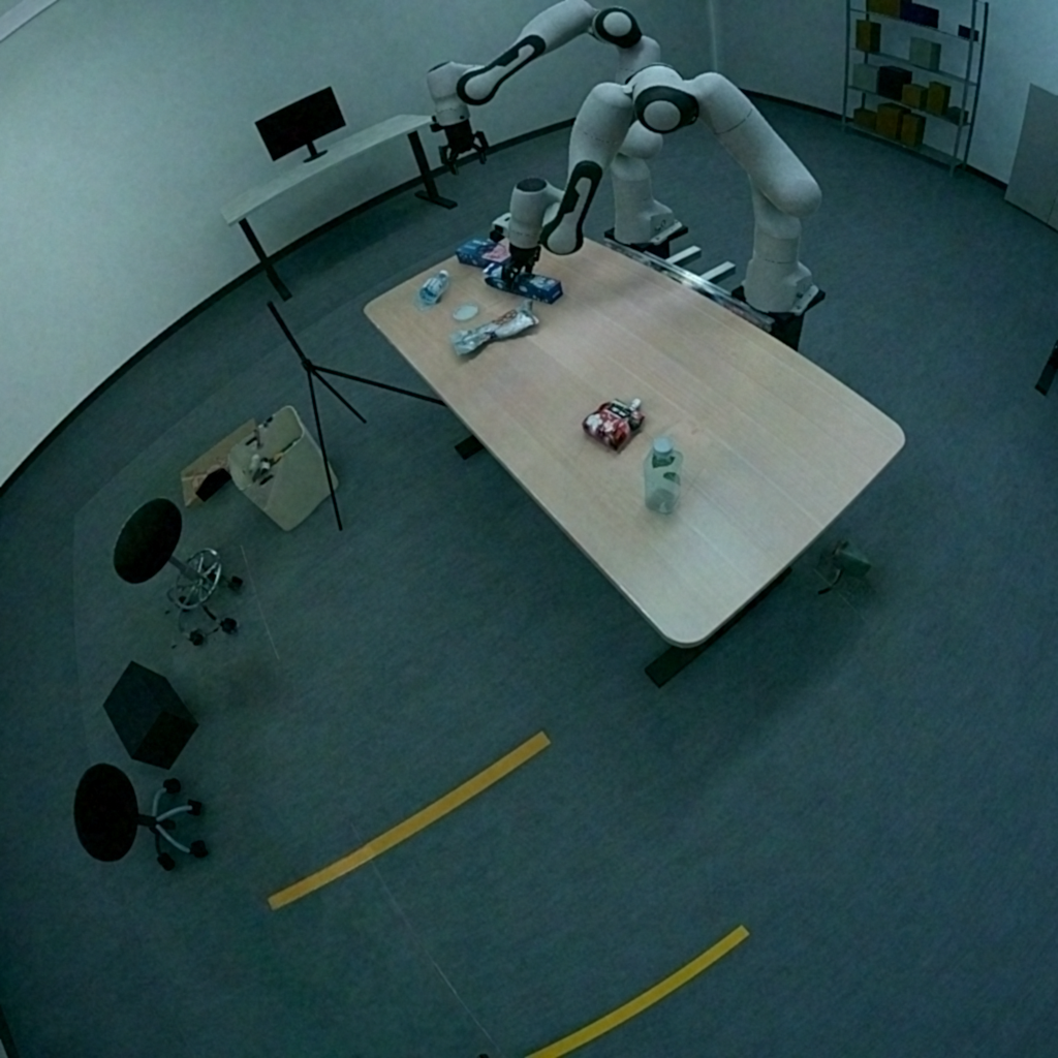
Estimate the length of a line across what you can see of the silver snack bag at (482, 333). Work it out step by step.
Actual size: about 21.1 cm
Endpoints: (454, 346), (532, 311)
Size in pixels = sqrt((532 - 454)^2 + (346 - 311)^2) = 85 px
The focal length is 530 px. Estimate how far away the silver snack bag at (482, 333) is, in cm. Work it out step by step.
Distance from the camera = focal length * actual size / size in pixels = 530 * 21.1 / 85 = 131.6 cm
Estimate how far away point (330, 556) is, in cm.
191.0
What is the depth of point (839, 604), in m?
1.427
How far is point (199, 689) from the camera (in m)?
1.706
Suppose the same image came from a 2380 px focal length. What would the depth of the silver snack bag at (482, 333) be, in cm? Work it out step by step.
Distance from the camera = focal length * actual size / size in pixels = 2380 * 21.1 / 85 = 590.8 cm
